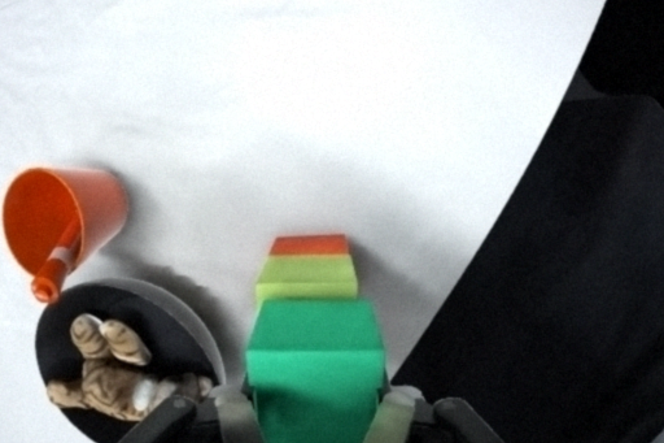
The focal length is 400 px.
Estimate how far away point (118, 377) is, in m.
0.271
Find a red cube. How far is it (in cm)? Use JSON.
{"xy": [317, 244], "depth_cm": 27.1}
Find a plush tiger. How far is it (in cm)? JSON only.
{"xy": [105, 344], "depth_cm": 30.4}
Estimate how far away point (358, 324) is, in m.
0.169
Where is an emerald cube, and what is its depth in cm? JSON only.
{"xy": [311, 348], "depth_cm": 14.8}
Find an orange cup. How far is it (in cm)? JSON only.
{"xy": [30, 216], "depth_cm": 24.0}
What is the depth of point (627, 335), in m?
0.259
